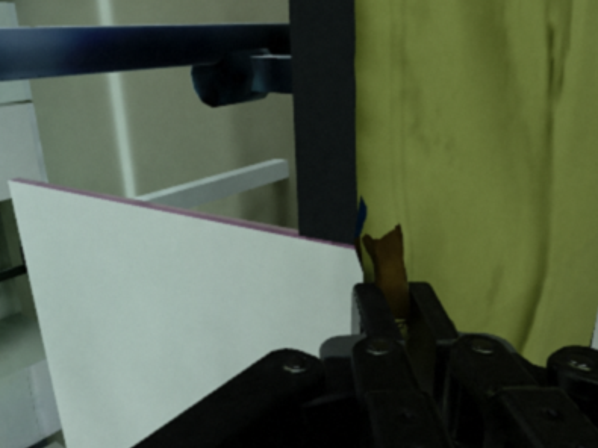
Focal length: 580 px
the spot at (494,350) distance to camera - 5 in
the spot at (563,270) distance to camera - 11 in
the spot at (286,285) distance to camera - 30 in
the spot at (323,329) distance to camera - 29 in
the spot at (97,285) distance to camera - 42 in
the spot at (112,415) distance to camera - 46 in
